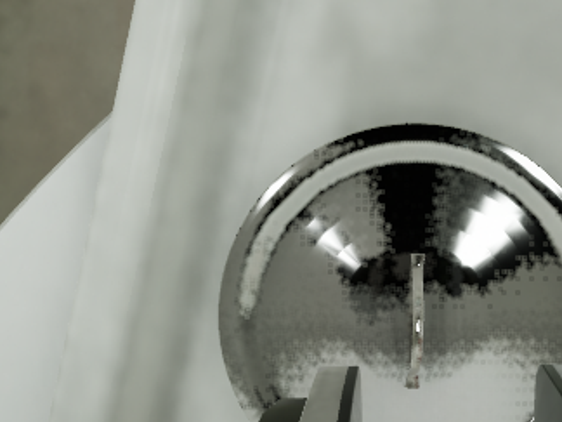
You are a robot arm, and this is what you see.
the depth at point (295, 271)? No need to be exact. I'd say 16 centimetres.
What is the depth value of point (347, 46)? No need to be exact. Close to 15 centimetres.
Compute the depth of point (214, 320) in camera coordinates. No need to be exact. Depth: 17 centimetres.
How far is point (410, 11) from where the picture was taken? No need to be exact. Its depth is about 15 centimetres.
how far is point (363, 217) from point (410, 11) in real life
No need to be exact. The distance is about 5 centimetres.
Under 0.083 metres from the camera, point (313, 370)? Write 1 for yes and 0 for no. 0
